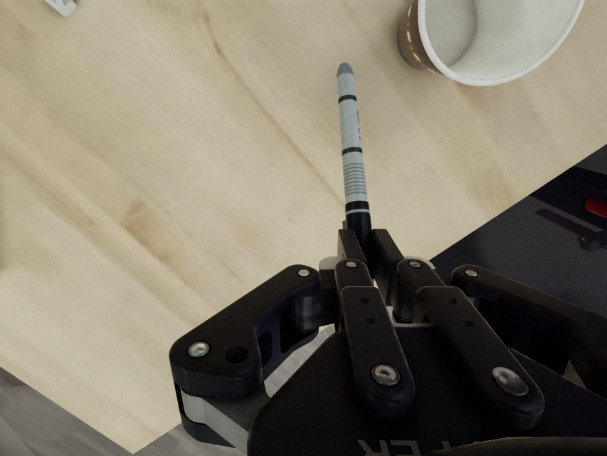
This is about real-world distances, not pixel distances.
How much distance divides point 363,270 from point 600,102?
12.81 inches

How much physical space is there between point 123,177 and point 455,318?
1.089 feet

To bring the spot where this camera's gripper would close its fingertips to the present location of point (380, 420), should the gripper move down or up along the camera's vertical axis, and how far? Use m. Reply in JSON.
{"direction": "down", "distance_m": 0.030}

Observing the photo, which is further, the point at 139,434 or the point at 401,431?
the point at 139,434

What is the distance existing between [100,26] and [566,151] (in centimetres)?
43.1

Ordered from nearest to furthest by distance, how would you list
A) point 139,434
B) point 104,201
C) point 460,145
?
point 460,145 < point 104,201 < point 139,434

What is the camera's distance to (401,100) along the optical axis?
29.9 centimetres

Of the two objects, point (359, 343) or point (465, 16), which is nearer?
point (359, 343)

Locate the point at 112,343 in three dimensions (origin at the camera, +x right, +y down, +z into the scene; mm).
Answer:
(-238, 143, 406)

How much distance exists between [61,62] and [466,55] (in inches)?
13.60

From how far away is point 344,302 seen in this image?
0.318 ft

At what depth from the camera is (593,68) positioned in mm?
289

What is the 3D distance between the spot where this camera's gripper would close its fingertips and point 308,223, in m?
0.17

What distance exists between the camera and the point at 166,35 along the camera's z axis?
27.9cm

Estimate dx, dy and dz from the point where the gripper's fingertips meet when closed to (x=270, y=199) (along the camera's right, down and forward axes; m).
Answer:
(-0.064, -0.039, 0.163)

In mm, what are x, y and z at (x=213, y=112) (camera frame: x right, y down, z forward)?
(-82, -106, 303)

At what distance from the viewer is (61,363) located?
41.9cm

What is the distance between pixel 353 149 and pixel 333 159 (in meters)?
0.14

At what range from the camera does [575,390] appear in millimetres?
76

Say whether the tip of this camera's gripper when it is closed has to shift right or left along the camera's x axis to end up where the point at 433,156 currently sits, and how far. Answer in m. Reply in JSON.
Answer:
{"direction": "right", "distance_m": 0.094}

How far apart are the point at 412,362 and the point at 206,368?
0.165ft

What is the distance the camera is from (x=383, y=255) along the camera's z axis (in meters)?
0.14

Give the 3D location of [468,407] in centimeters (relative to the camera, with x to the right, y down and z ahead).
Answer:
(3.5, 3.8, 7.2)

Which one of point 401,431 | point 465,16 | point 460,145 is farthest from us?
point 460,145

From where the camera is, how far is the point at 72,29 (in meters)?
0.28

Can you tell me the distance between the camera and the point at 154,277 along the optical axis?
37.0 centimetres
